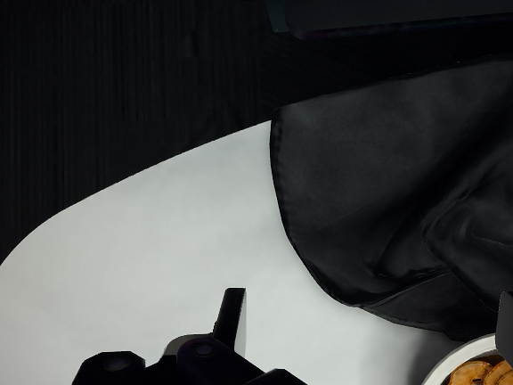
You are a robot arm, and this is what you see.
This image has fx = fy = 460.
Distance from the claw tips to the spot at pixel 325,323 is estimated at 9 in.
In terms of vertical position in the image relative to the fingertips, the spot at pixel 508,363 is further down.
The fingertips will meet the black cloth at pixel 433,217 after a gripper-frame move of 4 in right, 1 in down and 8 in forward.
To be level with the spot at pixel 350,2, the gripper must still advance 6 in.
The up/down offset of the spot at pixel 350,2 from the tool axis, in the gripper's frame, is 5 in up.
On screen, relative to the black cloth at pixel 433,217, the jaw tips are lower.
